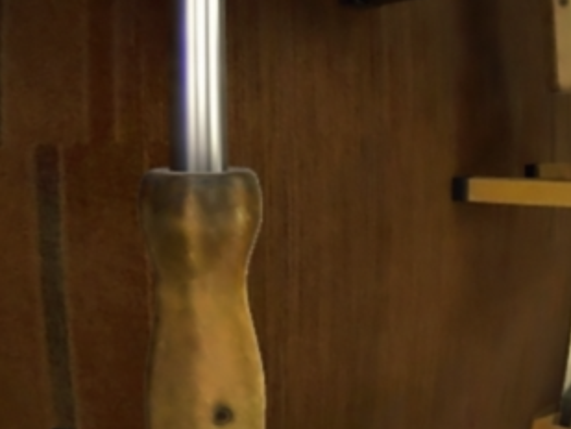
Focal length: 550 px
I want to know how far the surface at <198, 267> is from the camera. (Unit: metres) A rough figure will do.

~0.14 metres

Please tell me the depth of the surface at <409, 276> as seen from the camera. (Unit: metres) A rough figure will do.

~1.65 metres

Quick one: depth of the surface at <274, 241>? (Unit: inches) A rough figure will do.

~50 inches

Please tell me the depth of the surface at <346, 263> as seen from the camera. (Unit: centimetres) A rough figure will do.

~145 centimetres

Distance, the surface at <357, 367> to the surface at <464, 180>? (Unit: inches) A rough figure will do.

~27 inches

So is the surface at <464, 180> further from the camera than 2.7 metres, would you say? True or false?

false

